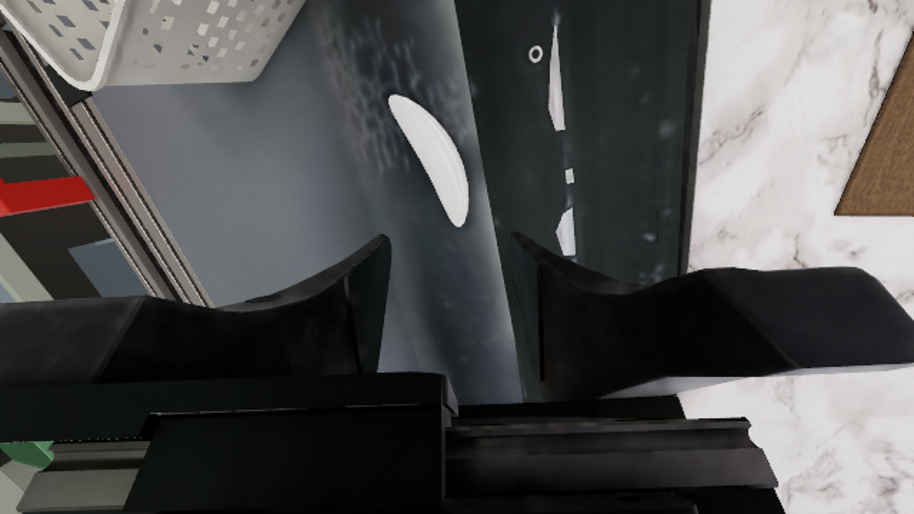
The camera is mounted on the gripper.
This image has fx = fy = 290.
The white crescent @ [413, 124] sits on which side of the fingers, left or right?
Left
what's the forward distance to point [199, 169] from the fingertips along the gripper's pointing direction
About 6.6 in
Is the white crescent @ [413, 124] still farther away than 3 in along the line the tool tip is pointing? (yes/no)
Yes
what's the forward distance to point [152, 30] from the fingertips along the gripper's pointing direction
About 4.6 in
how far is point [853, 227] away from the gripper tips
About 10.4 in
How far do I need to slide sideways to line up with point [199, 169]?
Left 10.6 in
